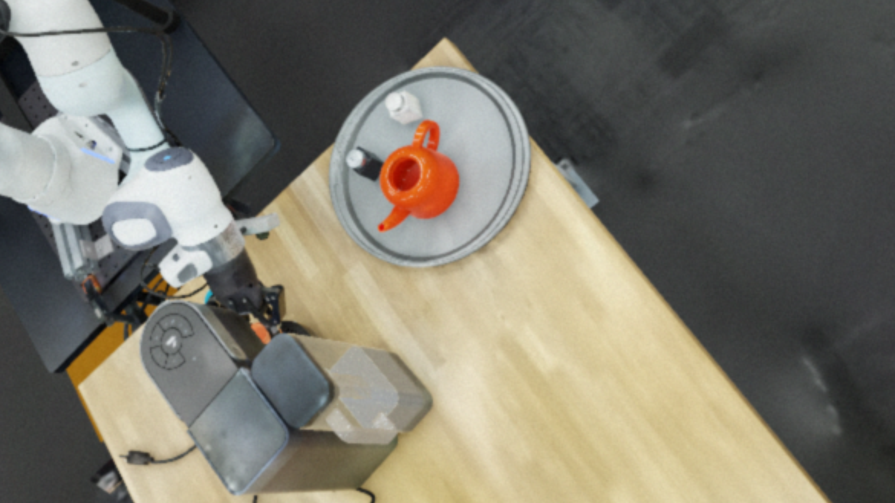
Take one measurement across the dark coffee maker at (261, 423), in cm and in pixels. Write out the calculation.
Physical span ≈ 38.5 cm
Endpoints: (142, 332), (348, 490)
Span in the image = sqrt((348 - 142)^2 + (490 - 332)^2) = 260 px
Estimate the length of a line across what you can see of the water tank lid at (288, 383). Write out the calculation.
Physical span ≈ 8.3 cm
Endpoints: (269, 399), (316, 361)
Span in the image = sqrt((316 - 269)^2 + (399 - 361)^2) = 60 px
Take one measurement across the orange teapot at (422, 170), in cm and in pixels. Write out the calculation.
Physical span ≈ 12.0 cm
Endpoints: (379, 183), (452, 162)
Span in the image = sqrt((452 - 379)^2 + (183 - 162)^2) = 76 px
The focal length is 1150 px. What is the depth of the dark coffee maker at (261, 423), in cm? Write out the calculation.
Distance = focal length * physical span / span in the image = 1150 * 38.5 / 260 = 170.3 cm
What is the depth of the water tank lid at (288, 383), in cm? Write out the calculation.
Distance = focal length * physical span / span in the image = 1150 * 8.3 / 60 = 159.1 cm
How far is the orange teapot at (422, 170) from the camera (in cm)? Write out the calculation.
Distance = focal length * physical span / span in the image = 1150 * 12.0 / 76 = 181.6 cm
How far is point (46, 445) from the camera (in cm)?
299.7
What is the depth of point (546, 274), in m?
1.704
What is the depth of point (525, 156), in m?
1.750
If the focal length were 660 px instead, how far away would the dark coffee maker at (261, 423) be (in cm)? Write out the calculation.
Distance = focal length * physical span / span in the image = 660 * 38.5 / 260 = 97.7 cm
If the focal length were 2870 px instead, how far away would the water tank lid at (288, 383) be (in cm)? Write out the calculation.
Distance = focal length * physical span / span in the image = 2870 * 8.3 / 60 = 397.0 cm
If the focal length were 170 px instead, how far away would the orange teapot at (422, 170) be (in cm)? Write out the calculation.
Distance = focal length * physical span / span in the image = 170 * 12.0 / 76 = 26.8 cm
